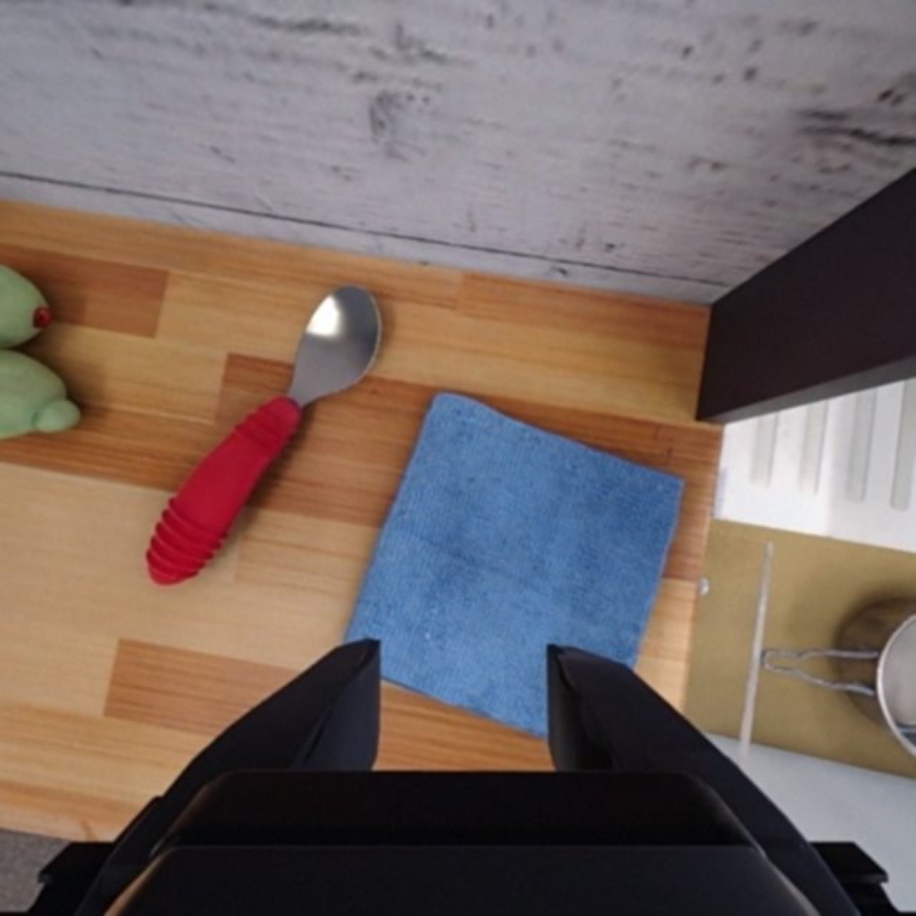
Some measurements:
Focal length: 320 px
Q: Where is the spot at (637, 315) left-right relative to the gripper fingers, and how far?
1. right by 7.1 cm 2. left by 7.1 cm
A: 1. right by 7.1 cm
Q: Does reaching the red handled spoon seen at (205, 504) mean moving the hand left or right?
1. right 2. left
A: 2. left
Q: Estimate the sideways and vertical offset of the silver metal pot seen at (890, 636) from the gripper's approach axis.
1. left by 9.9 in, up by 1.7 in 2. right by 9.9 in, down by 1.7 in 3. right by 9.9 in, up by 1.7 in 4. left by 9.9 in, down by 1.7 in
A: 2. right by 9.9 in, down by 1.7 in
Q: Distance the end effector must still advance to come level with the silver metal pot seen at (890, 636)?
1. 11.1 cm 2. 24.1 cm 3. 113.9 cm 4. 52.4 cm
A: 1. 11.1 cm
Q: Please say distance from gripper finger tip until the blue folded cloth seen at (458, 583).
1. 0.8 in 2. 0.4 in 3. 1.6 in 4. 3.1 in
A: 3. 1.6 in
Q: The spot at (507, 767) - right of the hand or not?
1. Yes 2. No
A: 1. Yes
